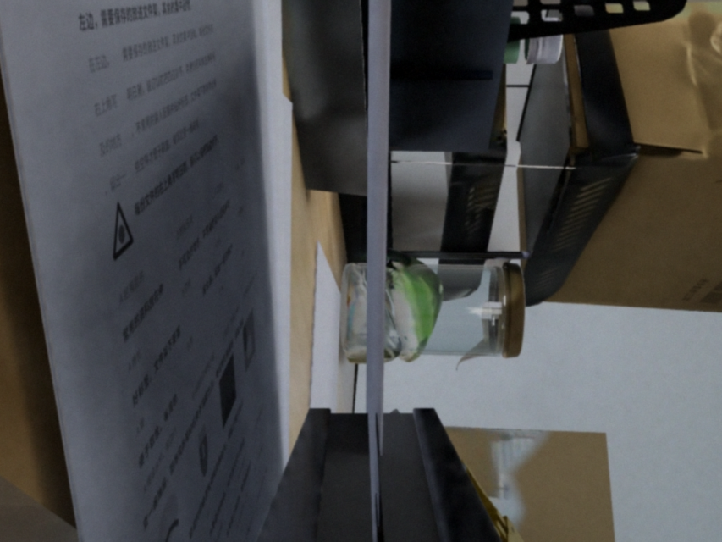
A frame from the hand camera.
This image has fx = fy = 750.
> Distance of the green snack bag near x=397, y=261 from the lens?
31.9in
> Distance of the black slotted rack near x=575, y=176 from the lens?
28.2in
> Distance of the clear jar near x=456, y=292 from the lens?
30.8in
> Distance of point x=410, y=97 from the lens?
19.6in
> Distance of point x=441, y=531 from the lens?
4.0in
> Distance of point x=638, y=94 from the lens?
28.1in
